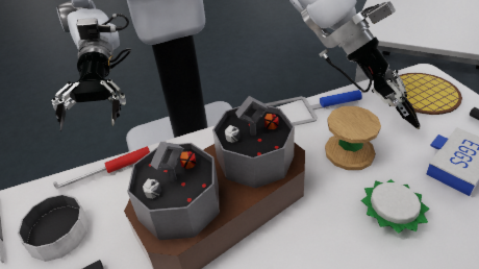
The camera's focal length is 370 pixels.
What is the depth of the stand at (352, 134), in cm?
74.0
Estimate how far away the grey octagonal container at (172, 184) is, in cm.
58.0
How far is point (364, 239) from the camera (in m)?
0.620
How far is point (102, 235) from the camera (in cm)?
67.3
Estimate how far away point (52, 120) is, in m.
2.126
